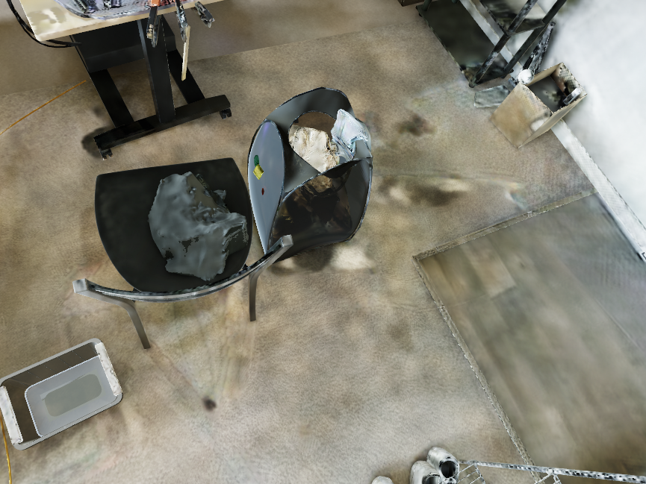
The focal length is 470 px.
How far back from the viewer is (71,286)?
5.940 ft

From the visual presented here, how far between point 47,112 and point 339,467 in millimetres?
1927

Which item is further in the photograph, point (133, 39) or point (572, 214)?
point (572, 214)

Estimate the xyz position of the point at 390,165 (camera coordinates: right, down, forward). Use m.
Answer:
(0.337, -0.381, 2.319)

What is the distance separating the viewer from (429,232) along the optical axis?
2.218 metres

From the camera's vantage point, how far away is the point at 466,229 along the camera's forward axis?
2.265 meters

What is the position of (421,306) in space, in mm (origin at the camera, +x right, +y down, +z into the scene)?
(435, 282, 2068)

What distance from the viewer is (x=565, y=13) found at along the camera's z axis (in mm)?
2305

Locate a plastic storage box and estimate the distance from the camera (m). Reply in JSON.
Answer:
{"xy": [24, 396], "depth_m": 1.638}

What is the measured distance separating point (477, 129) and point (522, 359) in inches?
47.82

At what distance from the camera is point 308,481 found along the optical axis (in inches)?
67.75

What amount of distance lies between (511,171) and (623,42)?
29.02 inches

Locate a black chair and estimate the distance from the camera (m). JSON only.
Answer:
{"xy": [143, 258], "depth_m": 1.427}

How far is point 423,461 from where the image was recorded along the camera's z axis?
70.94 inches

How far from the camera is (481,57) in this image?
2.663 meters

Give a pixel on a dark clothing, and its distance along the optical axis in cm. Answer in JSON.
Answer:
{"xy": [195, 248], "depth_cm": 140.4}

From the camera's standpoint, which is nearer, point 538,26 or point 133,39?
point 133,39

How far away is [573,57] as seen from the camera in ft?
7.733

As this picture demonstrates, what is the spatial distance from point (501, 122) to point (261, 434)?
1.956m

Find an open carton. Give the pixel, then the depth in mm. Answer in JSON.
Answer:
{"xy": [520, 115], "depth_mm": 2389}

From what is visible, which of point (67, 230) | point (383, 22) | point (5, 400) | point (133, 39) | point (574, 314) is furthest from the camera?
point (383, 22)
